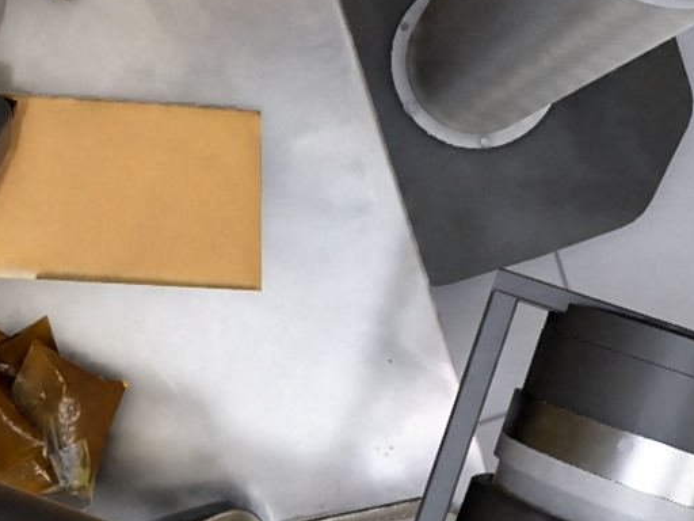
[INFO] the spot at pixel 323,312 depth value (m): 0.681
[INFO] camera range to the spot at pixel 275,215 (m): 0.679
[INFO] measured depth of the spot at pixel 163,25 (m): 0.675
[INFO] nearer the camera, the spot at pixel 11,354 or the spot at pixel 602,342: spot at pixel 602,342
